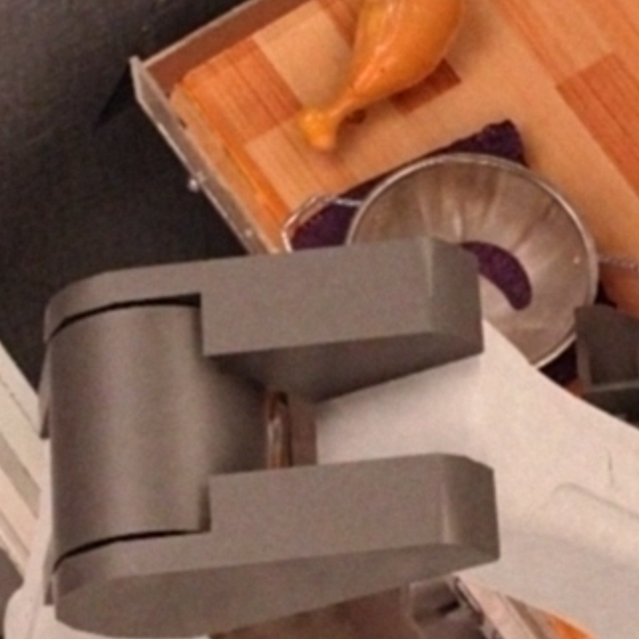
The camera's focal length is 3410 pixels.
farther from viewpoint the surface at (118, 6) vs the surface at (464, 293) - The surface at (118, 6)
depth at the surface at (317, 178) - 1.42 m
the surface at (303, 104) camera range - 1.43 m
